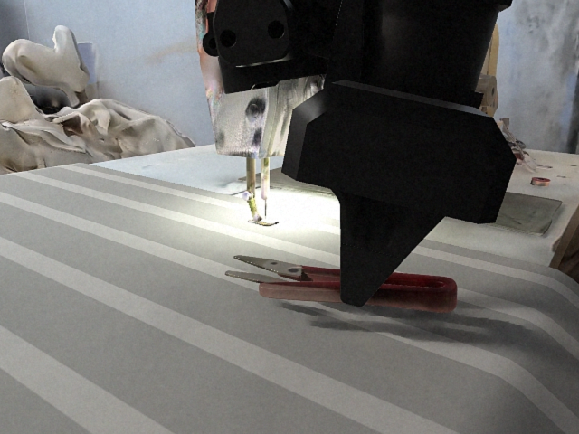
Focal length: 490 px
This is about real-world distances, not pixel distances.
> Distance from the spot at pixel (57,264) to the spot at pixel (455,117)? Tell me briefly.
Just about 27.8 cm.
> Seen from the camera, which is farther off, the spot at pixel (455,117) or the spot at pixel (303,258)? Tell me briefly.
Probably the spot at pixel (303,258).
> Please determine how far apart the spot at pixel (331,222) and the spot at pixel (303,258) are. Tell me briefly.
approx 8.3 cm
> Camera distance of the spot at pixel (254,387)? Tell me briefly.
About 20.1 cm.
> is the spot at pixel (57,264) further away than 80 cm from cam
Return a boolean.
false
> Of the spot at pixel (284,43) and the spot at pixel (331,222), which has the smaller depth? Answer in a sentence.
Pretty sure it's the spot at pixel (284,43).
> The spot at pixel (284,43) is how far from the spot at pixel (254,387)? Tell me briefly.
About 13.5 cm, straight-line.
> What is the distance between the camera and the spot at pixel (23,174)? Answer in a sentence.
Its depth is about 56.2 cm.
